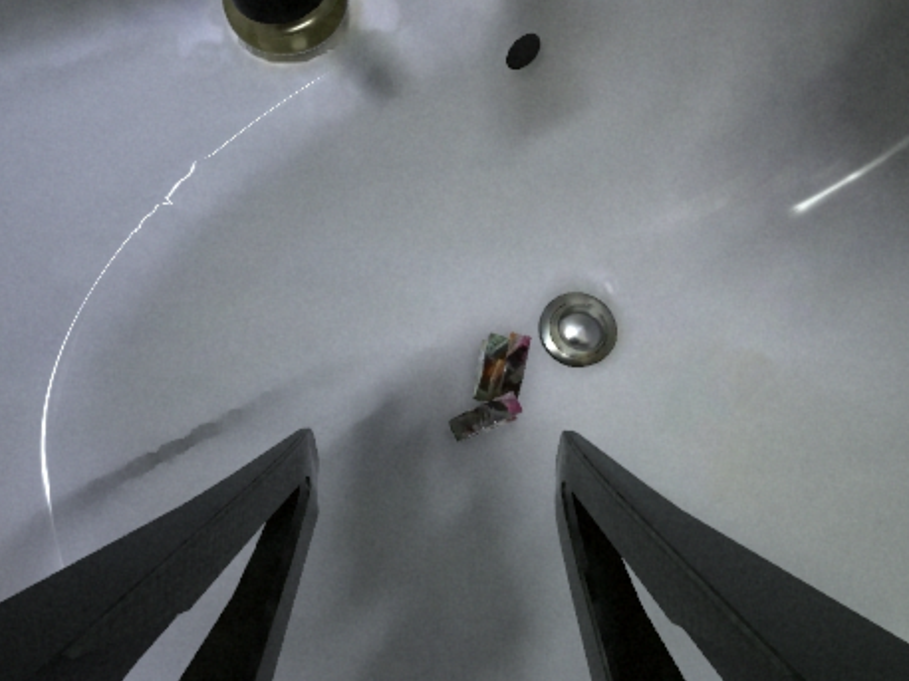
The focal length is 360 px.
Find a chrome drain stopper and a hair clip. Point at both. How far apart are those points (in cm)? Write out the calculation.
Chrome drain stopper: pixel (590, 326), depth ≈ 28.3 cm
Hair clip: pixel (519, 350), depth ≈ 27.5 cm
Difference across the image ≈ 6.1 cm
Depth difference = 28.3 - 27.5 = 0.8 cm
Straight-line distance = sqrt(difference across the image^2 + depth difference^2) = sqrt(6.1^2 + 0.8^2) = 6.2 cm
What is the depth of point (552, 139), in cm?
26.2
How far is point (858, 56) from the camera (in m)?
0.24
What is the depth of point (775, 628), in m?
0.04
